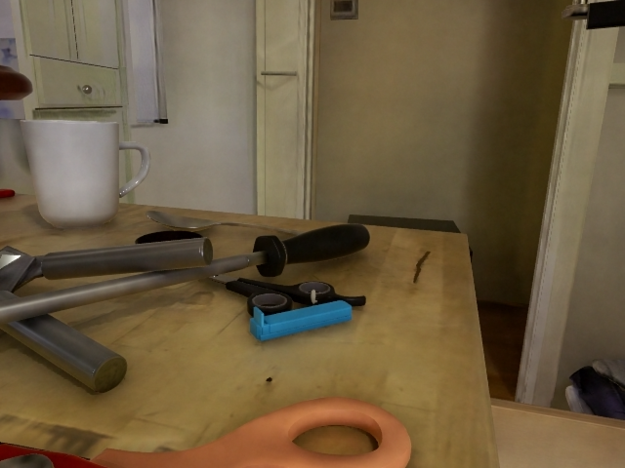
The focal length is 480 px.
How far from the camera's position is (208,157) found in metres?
1.799

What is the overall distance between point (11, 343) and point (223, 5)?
1.637 metres

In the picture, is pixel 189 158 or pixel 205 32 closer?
pixel 205 32

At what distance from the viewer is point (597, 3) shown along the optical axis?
1.665ft

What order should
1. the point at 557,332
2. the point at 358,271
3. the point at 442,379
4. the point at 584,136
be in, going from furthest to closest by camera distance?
the point at 557,332 → the point at 584,136 → the point at 358,271 → the point at 442,379

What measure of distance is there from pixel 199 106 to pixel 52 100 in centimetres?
48.4

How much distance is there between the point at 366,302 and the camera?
30.7cm

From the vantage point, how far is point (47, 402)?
0.650 ft

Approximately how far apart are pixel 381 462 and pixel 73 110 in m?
1.696

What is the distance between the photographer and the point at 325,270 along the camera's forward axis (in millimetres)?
365

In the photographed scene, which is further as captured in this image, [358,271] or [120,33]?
[120,33]

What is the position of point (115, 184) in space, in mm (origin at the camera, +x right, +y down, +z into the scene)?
(-190, -48, 466)

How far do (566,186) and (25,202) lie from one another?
4.702 ft

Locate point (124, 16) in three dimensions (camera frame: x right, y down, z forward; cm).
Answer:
(-68.1, -79.0, 174.4)

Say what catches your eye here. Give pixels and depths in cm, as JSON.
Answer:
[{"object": "metal can opener", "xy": [13, 258], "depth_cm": 29.2}, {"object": "white mug", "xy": [63, 189], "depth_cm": 43.3}, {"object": "metal spoon", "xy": [177, 222], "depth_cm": 47.1}, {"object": "small blue bag clip", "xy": [278, 325], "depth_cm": 25.3}]

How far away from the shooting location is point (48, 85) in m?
1.441

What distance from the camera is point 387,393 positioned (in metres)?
0.211

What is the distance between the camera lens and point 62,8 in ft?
4.880
